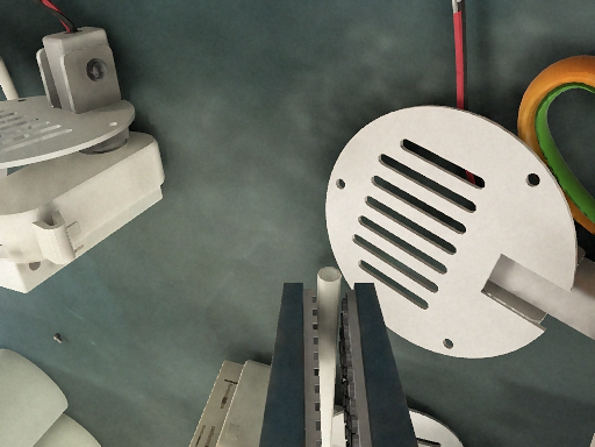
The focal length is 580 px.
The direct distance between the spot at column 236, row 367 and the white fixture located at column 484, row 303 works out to 0.179 m.
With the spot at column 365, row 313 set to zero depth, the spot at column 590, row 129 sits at 0.030 m.
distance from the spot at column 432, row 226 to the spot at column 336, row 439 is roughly 0.152 m
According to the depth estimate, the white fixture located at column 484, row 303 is 0.180 m from the camera.
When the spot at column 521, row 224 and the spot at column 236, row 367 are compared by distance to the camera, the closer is the spot at column 521, row 224.
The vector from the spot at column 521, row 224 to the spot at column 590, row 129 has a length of 0.032 m.
